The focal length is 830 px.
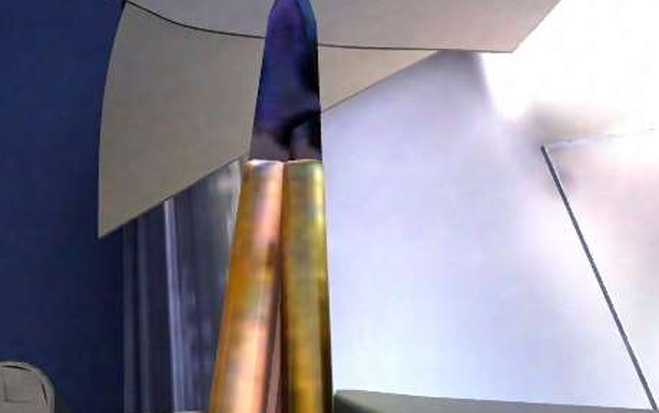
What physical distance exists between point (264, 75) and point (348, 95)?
0.129 metres

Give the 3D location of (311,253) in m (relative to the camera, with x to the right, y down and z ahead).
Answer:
(-0.002, 0.006, 0.111)

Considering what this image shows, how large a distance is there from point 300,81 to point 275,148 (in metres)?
0.016

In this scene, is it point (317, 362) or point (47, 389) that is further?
point (47, 389)

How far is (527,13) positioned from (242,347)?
0.706 feet

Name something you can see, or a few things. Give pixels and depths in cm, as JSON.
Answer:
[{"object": "orange snips", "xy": [285, 253], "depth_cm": 11.1}]

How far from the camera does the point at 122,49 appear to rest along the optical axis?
28.0cm

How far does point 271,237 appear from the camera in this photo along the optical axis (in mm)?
113

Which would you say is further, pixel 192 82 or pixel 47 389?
pixel 47 389

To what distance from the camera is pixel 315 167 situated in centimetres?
12.0

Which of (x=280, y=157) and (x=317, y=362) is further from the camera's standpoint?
(x=280, y=157)

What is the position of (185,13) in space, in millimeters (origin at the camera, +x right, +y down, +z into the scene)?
(-50, -67, 289)

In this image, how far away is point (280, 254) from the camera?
0.115 meters

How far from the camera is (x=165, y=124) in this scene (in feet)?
0.849

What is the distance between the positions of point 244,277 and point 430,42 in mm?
185

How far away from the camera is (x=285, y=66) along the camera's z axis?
0.139m

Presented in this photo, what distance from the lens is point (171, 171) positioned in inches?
9.73

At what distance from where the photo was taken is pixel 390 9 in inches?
11.31
